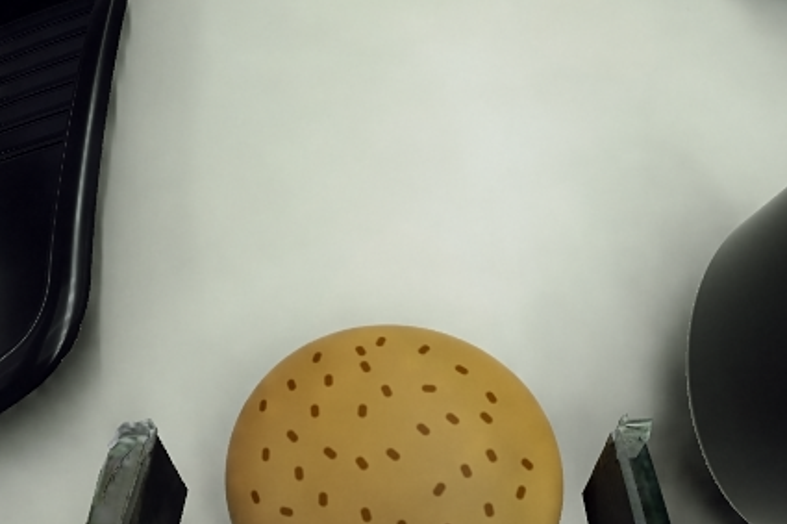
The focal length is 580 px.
- Say whether the spot at pixel column 528, row 191 is less than 2 inches from the pincer tips. Return a boolean.
- false
- The spot at pixel column 137, row 99 is to the right of the end effector, true? Return a boolean.
- false
- How far must I push the gripper forward so the fingertips line up with the black saucepan located at column 762, row 324?
- 0.2 inches
- how far the black baking pan located at column 6, row 73 from gripper fingers
- 10.3 inches
- Tell me the distance from the viewpoint to the spot at pixel column 330, row 39.
- 8.9 inches
